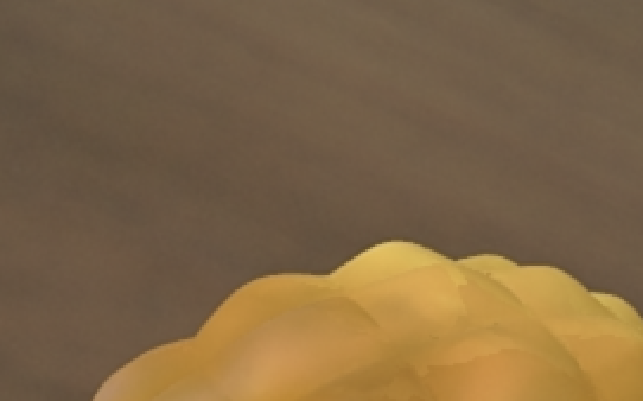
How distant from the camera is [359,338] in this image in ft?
1.683

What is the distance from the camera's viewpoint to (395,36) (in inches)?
24.13

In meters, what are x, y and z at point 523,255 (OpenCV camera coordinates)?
(0.023, 0.006, 0.601)

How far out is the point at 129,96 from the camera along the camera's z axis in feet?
1.989

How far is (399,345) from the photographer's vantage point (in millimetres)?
513

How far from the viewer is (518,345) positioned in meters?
0.509

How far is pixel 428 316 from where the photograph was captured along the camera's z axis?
1.689ft

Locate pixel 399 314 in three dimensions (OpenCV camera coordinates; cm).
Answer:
(0.8, 1.1, 51.6)

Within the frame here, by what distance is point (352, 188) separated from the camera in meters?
0.603

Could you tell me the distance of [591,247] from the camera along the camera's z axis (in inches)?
23.72

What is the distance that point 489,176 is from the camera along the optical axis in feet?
1.987

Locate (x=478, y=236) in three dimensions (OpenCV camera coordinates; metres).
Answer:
(0.018, 0.004, 0.602)
